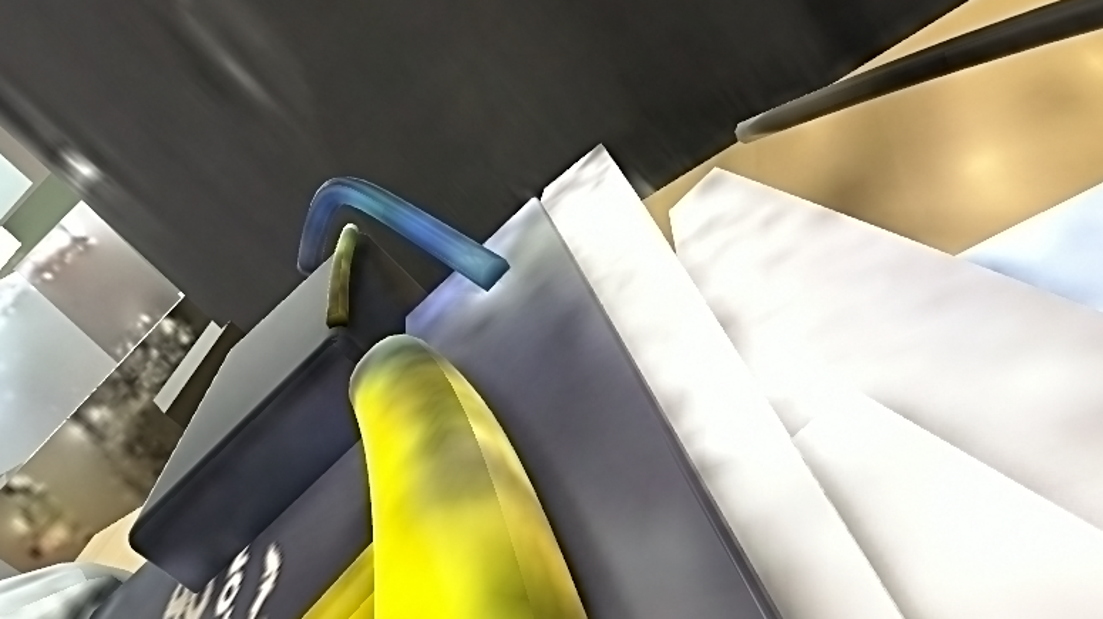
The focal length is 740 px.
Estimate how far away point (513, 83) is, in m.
0.974
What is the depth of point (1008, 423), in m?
0.076
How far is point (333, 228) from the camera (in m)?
1.226
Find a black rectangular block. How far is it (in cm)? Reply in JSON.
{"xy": [275, 421], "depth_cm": 16.6}
